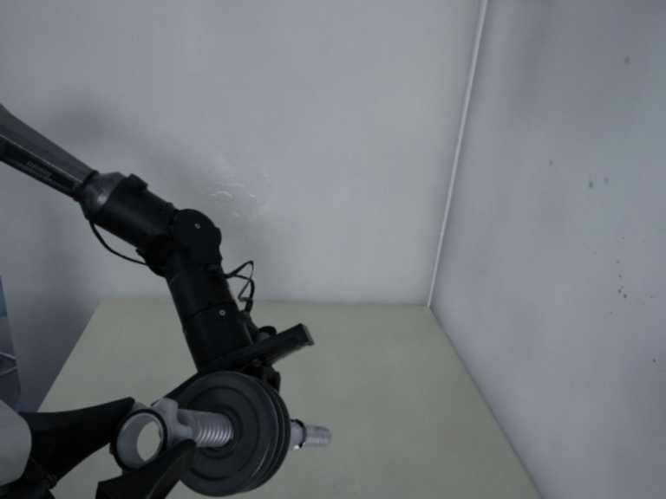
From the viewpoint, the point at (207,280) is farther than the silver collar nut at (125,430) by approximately 18.5 centimeters.
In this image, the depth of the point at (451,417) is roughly 81.1 centimeters.
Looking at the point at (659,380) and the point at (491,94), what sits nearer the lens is the point at (659,380).
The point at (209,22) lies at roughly 87.4 centimeters from the camera.
